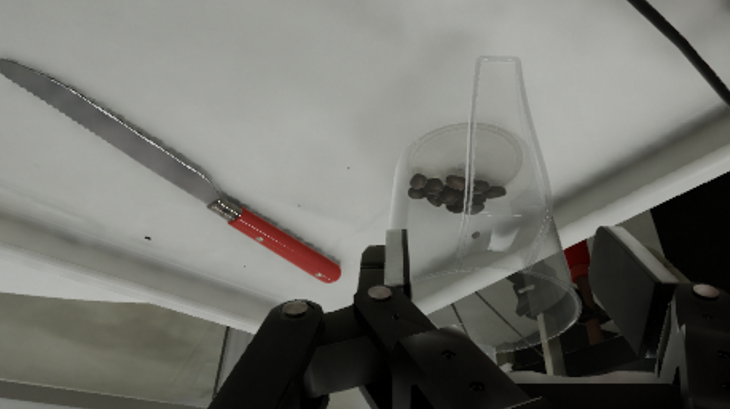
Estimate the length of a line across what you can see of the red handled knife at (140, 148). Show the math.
Actual size ≈ 20.4 cm
Opposite edges: (2, 58), (338, 279)
Apparent size = √((338 − 2)² + (279 − 58)²) = 402 px
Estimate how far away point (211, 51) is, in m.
0.212
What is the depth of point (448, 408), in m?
0.083
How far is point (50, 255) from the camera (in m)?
0.312
